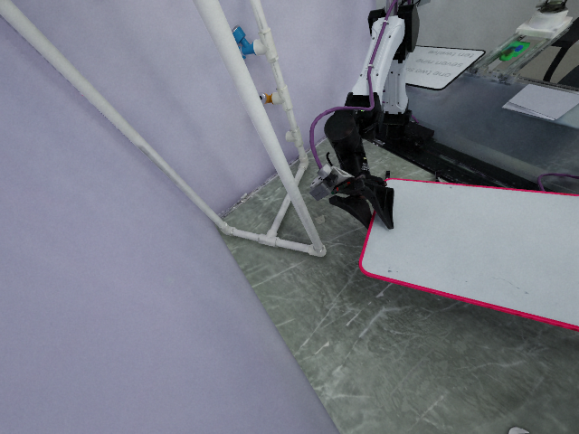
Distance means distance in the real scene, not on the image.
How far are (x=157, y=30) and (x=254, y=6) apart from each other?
0.774 ft

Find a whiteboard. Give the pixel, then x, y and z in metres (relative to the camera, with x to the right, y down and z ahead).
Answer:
(419, 69), at (0.583, -0.664, 1.063)

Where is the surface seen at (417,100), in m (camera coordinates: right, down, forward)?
(0.541, -0.491, 1.001)

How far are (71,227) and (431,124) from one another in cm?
107.6

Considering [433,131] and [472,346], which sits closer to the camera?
[472,346]

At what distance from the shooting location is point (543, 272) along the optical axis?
35.8 centimetres

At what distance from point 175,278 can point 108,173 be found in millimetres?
206

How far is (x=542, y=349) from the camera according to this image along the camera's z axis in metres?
0.494

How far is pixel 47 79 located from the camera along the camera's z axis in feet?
1.379

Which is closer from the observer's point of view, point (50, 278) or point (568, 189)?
point (50, 278)

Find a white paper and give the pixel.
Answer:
(530, 94)

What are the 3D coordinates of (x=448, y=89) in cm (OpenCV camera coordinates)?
(66.4, -53.5, 99.0)

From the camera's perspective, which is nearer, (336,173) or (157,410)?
(157,410)

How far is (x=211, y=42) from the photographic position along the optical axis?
64.3cm

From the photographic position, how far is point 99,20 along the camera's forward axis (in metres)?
0.494

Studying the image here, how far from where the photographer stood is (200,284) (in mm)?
402

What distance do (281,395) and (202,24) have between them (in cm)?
84.2

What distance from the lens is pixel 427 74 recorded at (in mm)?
1021

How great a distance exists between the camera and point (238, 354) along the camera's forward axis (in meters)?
0.347
